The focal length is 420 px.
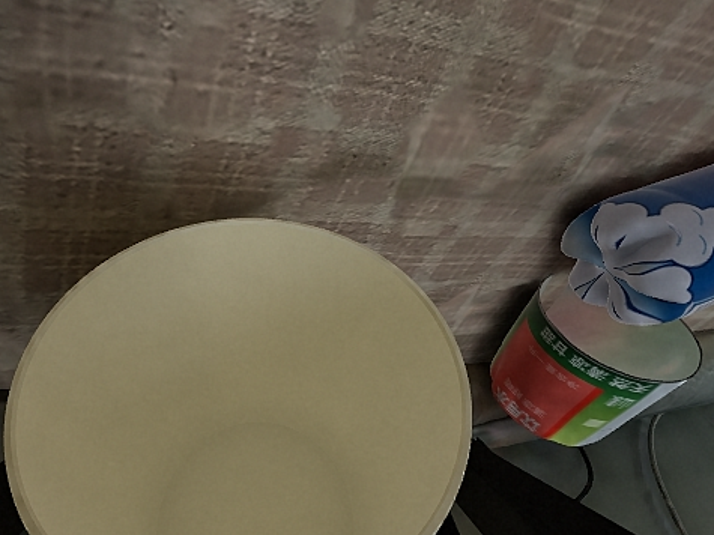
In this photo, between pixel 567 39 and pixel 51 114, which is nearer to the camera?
pixel 51 114

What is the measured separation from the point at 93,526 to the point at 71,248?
0.11 m

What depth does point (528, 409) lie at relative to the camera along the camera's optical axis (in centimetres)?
28.2

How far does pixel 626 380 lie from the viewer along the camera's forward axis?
0.24m

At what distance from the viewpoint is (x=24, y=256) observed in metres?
0.13

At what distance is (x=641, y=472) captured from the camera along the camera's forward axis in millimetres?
377

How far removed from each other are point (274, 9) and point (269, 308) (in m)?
0.09

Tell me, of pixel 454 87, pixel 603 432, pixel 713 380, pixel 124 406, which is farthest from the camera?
pixel 713 380

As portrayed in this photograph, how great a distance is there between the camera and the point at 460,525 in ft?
0.88

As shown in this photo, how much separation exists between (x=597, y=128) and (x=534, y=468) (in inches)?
9.37

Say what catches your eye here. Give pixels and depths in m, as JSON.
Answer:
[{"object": "white paper cup", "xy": [235, 424], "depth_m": 0.151}]

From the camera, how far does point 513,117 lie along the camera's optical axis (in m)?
0.19

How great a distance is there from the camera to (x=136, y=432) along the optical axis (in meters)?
0.11

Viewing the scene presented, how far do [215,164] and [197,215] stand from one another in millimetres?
23

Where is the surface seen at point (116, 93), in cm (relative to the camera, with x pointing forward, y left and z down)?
(11.6, 7.3, -5.2)

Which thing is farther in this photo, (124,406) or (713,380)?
(713,380)

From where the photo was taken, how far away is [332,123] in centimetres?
15.5

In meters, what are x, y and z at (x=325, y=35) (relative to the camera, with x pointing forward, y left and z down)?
(0.134, 0.012, -0.073)
